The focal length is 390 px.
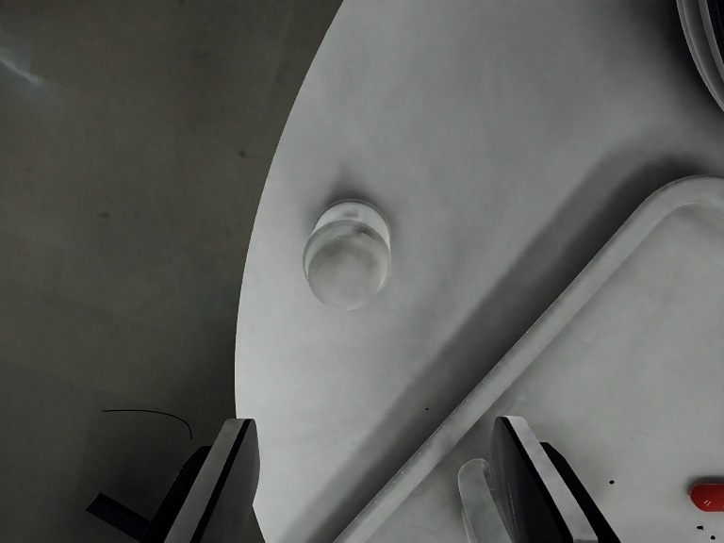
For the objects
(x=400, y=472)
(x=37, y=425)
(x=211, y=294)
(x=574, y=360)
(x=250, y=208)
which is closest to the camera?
(x=574, y=360)

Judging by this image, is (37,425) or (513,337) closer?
(513,337)

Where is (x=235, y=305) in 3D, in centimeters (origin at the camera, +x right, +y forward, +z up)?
(-33.3, 102.5, -9.0)

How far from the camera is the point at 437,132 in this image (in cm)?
20.1

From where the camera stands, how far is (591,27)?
0.607ft

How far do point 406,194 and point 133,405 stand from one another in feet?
4.016

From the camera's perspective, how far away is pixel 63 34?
2.745 feet

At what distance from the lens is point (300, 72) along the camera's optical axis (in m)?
0.849

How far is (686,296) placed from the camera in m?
0.220

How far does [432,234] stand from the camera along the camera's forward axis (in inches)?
8.56

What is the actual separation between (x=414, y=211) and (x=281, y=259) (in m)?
0.080

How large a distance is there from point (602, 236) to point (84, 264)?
115.0 centimetres

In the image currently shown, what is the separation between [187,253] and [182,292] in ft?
0.362

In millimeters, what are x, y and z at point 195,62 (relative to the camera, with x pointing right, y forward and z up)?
(-362, 848, 454)

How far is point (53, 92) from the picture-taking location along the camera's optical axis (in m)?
0.873

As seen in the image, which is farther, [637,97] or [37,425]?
[37,425]

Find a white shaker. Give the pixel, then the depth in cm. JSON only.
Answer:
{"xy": [352, 272], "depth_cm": 15.0}

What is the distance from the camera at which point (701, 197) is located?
18.0 centimetres
